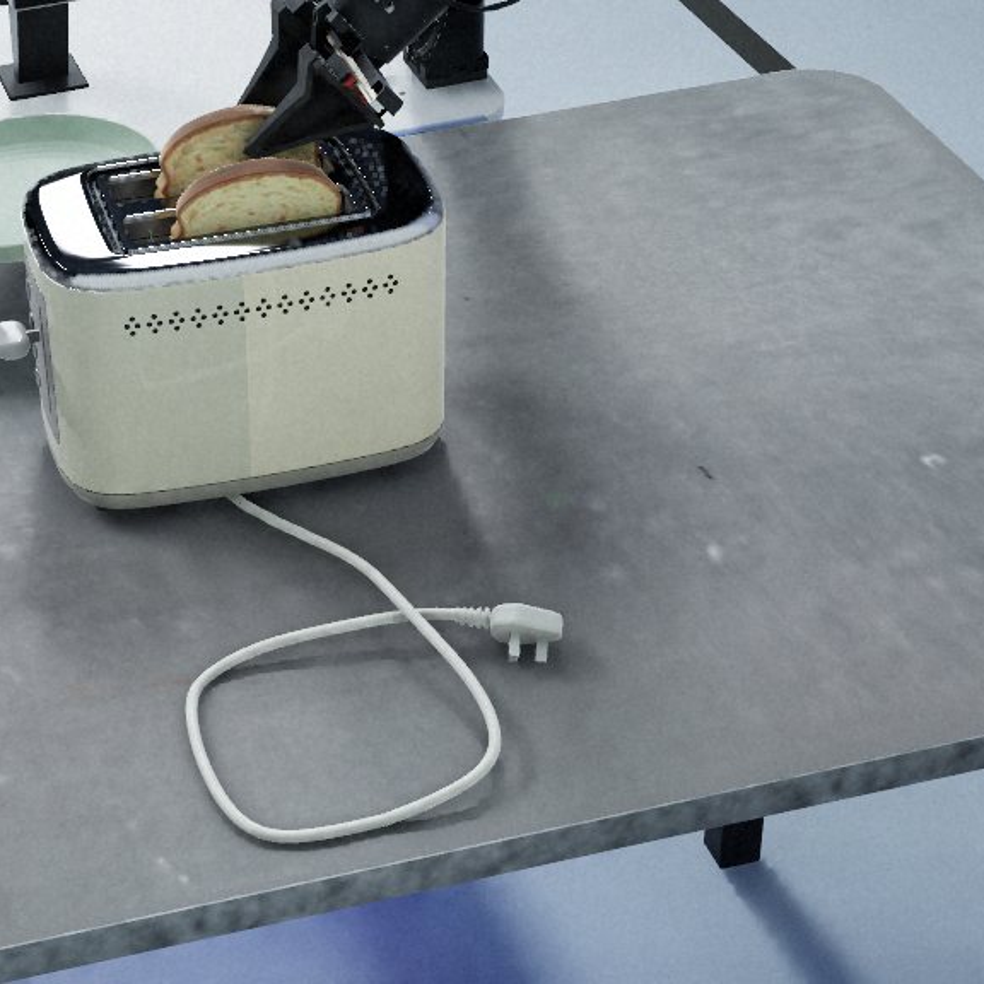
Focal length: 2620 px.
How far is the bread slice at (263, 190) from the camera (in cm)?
154.2
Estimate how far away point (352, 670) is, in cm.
150.1
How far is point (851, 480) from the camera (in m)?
1.618
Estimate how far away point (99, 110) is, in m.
2.086
